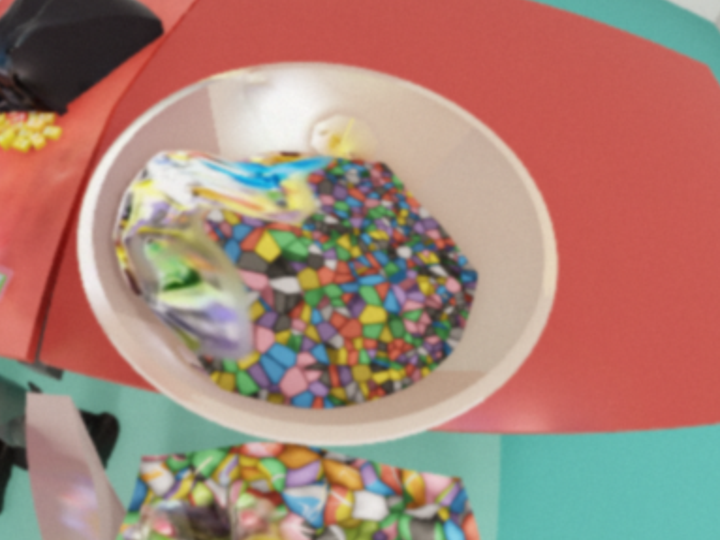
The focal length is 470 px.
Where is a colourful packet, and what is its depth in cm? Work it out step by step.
Location: (239, 341)
Edge pixels: (178, 315), (292, 341)
Apparent size = sqrt((292 - 178)^2 + (341 - 315)^2) = 117 px
Real size ≈ 8.9 cm
Distance = focal length * real size / apparent size = 470 * 8.9 / 117 = 35.8 cm
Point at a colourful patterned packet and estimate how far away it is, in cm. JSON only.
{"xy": [418, 533], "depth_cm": 46.9}
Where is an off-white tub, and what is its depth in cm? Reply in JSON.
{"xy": [264, 115], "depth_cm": 49.2}
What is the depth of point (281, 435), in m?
0.275
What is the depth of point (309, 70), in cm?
47.8
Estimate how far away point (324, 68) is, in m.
0.478
